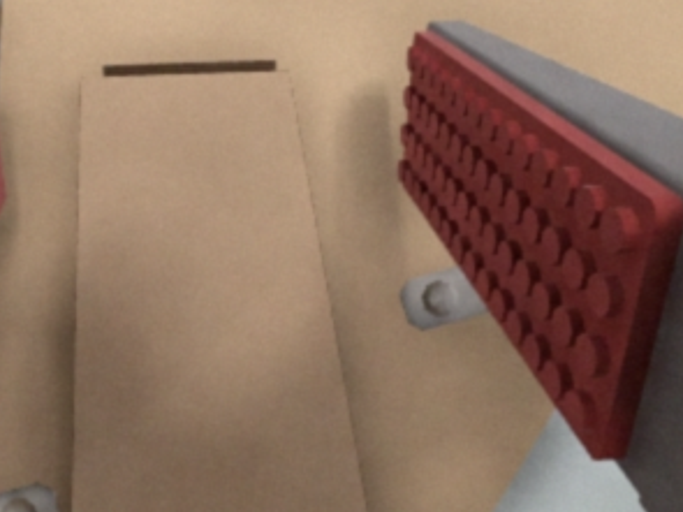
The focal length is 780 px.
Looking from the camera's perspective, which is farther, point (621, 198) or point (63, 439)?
point (63, 439)

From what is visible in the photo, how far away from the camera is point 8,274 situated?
0.118 metres

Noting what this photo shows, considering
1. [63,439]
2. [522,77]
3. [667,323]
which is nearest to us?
[667,323]

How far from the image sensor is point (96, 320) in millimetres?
117

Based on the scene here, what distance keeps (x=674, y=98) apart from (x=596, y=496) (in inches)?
2.65

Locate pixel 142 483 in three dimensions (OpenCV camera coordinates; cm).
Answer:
(-3.0, 3.5, 11.7)

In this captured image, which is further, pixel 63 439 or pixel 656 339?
pixel 63 439

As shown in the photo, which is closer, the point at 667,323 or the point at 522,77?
the point at 667,323

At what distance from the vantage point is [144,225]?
0.120m

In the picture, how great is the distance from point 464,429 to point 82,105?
8.0cm

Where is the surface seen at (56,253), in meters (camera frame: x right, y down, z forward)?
(-0.046, 0.000, 0.120)

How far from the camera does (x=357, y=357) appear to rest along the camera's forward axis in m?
0.128

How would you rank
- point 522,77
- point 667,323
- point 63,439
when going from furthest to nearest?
point 63,439 > point 522,77 > point 667,323

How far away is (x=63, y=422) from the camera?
118 mm

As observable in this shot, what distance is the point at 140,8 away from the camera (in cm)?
12.6

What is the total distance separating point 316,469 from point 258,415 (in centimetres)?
1.2

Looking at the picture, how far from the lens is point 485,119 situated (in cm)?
7.8

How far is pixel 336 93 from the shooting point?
0.131 metres

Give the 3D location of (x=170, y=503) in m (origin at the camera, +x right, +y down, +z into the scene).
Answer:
(-0.026, 0.038, 0.117)

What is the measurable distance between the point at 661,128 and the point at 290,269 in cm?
6.8

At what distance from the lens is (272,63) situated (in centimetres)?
12.6

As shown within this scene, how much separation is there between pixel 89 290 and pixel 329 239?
0.130 ft
